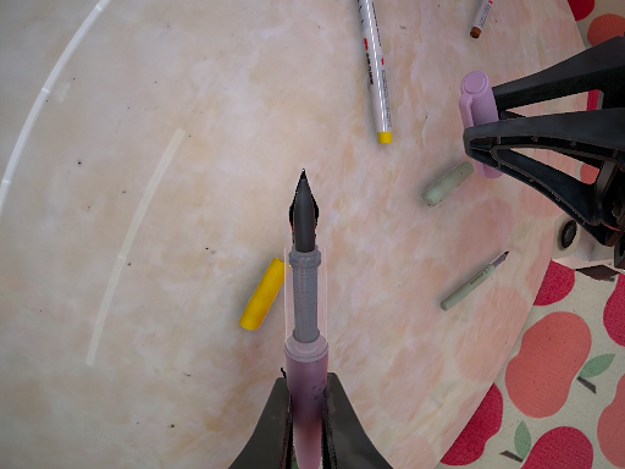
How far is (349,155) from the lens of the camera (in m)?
0.18

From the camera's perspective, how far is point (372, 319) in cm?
22.8

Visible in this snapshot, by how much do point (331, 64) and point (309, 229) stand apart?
139 millimetres

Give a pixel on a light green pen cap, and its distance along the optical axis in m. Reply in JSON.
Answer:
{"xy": [441, 194], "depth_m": 0.213}

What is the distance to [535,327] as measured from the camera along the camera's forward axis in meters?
0.44

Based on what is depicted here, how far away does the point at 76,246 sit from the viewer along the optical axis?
12.1 centimetres

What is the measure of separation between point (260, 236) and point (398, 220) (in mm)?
101

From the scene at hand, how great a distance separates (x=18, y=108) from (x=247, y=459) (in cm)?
16.4

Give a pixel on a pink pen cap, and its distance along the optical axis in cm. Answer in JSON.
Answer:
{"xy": [475, 110], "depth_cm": 10.2}

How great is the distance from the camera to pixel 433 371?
300 mm

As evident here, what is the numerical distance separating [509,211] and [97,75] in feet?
1.23

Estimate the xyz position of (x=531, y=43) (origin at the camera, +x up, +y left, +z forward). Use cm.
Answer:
(23.6, -27.0, 27.4)

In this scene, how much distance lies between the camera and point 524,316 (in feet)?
1.37

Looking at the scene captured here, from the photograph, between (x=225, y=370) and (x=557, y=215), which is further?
(x=557, y=215)

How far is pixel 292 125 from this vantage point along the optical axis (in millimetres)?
162

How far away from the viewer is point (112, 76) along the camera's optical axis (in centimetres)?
11.2

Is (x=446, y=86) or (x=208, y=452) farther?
(x=446, y=86)

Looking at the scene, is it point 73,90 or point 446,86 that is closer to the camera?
point 73,90

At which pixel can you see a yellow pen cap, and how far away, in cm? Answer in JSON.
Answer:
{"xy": [266, 292], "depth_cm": 16.5}

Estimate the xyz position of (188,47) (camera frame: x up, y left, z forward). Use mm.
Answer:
(90, 59, 125)
